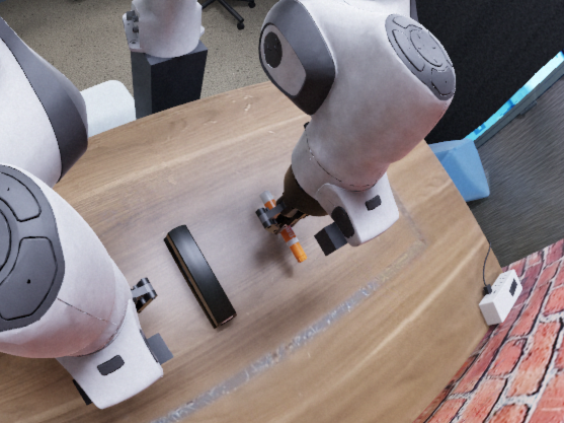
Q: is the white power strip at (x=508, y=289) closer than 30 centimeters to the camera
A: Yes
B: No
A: B
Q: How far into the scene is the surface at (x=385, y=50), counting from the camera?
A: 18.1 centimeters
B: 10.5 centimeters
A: A
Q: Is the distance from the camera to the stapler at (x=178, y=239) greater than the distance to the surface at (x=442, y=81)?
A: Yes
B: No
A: A
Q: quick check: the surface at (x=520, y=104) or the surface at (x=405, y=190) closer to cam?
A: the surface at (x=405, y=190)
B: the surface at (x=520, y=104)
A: A
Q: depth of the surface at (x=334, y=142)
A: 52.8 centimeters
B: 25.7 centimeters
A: B
